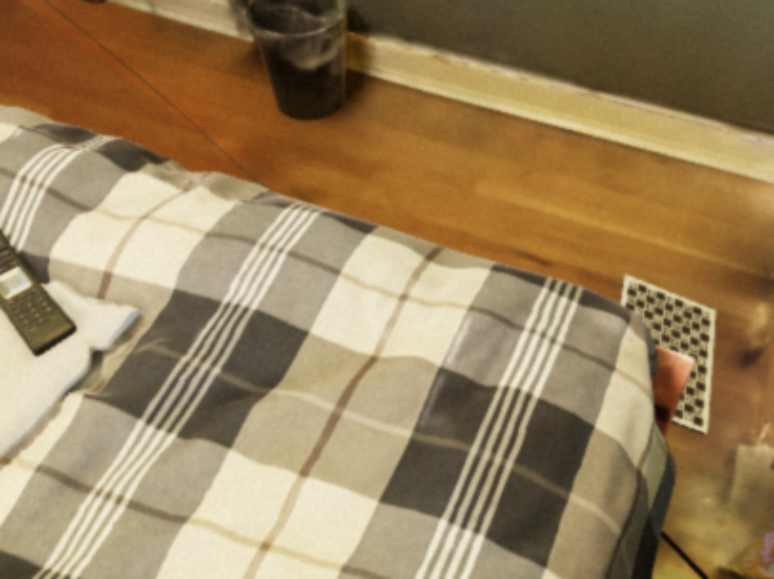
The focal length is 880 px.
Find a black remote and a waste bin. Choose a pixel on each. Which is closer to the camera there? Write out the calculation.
Black remote: pixel (25, 303), depth: about 92.5 cm
Waste bin: pixel (292, 61), depth: about 196.9 cm
Compare the depths: 92.5 < 196.9
Closer to the camera: black remote
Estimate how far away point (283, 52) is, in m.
1.951
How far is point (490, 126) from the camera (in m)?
2.086
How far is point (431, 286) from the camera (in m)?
0.908
